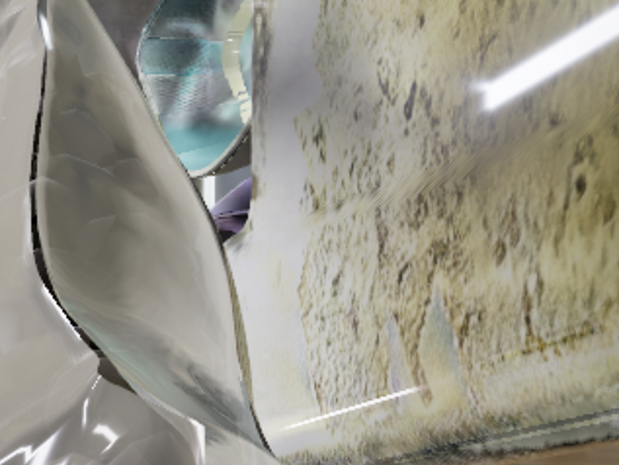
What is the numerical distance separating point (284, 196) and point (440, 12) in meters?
0.125

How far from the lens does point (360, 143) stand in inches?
19.83

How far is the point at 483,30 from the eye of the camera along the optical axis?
1.412 feet

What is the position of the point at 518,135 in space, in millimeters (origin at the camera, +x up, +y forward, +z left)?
(22, 408, -48)

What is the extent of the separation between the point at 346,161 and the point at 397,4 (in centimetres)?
5.2

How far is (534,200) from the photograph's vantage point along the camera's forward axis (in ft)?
1.307

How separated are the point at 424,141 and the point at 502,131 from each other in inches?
1.82

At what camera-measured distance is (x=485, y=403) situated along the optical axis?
1.382ft

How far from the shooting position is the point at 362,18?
0.509 m

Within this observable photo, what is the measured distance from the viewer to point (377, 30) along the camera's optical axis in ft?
1.630

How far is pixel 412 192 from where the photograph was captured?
465 mm

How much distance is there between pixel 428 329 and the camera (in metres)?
0.449

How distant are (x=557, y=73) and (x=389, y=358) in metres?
0.111

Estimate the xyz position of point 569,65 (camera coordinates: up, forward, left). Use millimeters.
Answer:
(36, 387, -57)

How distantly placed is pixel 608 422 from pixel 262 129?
239 mm

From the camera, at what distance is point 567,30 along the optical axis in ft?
1.277

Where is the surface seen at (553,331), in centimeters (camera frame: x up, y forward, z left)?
(-2.2, 38.5, -5.3)
